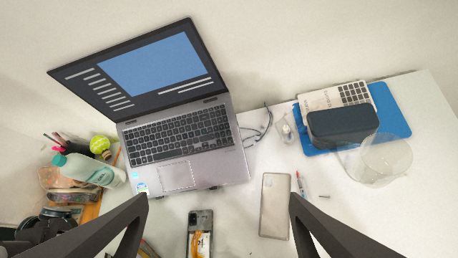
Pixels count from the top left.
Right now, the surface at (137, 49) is 0.436m from the gripper tips.
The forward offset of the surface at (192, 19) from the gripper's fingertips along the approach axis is 0.371m.
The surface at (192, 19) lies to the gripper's left.
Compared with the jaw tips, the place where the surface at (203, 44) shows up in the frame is higher.
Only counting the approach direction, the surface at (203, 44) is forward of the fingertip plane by 0.395m.
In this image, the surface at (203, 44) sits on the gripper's left.
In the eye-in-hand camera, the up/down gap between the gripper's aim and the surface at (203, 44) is 0.062m up.
